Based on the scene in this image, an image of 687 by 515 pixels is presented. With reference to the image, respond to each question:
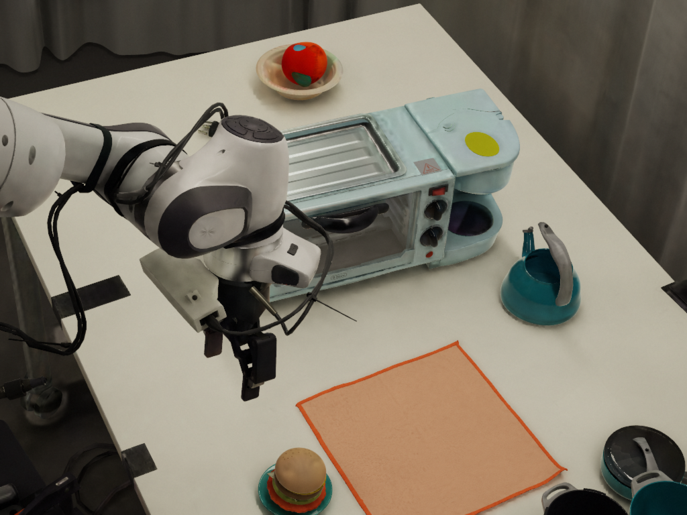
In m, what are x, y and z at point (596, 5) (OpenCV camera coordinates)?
(0.489, -0.488, 2.583)

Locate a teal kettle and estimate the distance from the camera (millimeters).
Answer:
[551,287], 2013 millimeters

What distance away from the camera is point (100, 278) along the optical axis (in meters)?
2.071

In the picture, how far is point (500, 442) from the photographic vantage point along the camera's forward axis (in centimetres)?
187.5

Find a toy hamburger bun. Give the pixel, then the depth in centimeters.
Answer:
(293, 463), 173.9 centimeters

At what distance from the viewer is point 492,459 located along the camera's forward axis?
1853 millimetres

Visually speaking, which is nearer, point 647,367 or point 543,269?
point 647,367

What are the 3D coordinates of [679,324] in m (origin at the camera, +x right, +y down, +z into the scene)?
(0.521, 0.103, 2.065)

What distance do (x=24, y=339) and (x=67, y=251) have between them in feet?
2.156

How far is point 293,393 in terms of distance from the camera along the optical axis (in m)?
1.922

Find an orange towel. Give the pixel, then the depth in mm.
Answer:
(392, 456), 1846 mm

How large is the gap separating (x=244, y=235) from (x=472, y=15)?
1.695 metres

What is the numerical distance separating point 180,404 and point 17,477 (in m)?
0.244

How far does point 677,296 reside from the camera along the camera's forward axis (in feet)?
6.887

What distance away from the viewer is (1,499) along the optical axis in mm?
1768

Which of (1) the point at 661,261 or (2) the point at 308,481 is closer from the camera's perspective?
(2) the point at 308,481

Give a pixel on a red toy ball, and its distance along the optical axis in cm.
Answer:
(308, 66), 240.7 cm

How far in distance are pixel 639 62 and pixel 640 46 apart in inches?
1.18

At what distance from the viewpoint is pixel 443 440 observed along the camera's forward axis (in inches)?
73.69

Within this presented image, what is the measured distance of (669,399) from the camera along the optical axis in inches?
76.80

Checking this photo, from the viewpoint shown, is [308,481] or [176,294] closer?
[176,294]
